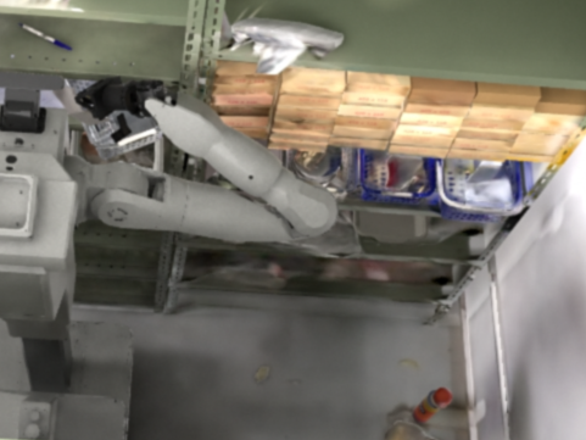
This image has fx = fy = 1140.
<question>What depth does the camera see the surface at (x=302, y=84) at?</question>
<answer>Maybe 2.63 meters.</answer>
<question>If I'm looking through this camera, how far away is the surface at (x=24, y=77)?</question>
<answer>I'd estimate 2.31 meters.</answer>
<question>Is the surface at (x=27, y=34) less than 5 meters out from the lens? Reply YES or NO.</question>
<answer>YES</answer>
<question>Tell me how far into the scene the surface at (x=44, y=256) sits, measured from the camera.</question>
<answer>2.20 meters.</answer>
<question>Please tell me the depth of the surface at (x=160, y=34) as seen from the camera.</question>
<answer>Roughly 2.67 meters from the viewpoint.</answer>
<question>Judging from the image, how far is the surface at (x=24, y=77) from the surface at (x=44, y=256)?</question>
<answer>About 0.39 meters, straight-line.</answer>
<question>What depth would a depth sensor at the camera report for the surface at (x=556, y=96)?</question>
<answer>Roughly 2.75 meters.</answer>
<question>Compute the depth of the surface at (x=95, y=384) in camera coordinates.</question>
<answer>The depth is 3.63 meters.</answer>
